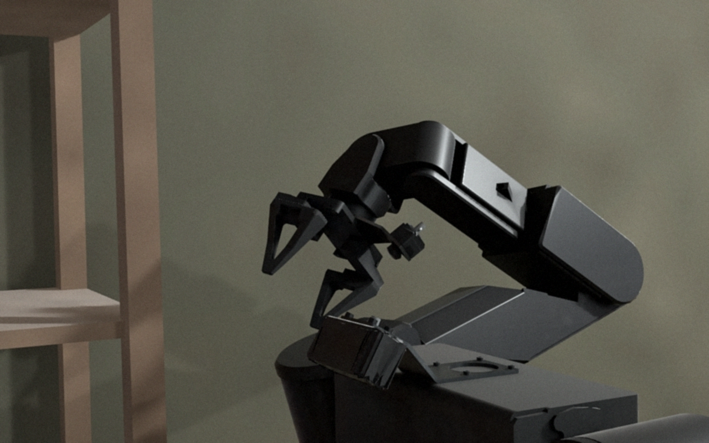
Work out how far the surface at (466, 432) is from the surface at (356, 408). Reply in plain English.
The distance of the surface at (466, 432) from the surface at (356, 408) is about 166 mm.

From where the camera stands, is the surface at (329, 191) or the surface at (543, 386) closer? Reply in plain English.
Measured from the camera, the closer of the surface at (329, 191) and the surface at (543, 386) is the surface at (543, 386).

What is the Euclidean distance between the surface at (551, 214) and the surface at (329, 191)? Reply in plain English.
Going straight from the surface at (551, 214) to the surface at (329, 191) covers 243 mm.

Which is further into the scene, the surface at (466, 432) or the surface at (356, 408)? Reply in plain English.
Between the surface at (466, 432) and the surface at (356, 408), the more distant from the lens is the surface at (356, 408).

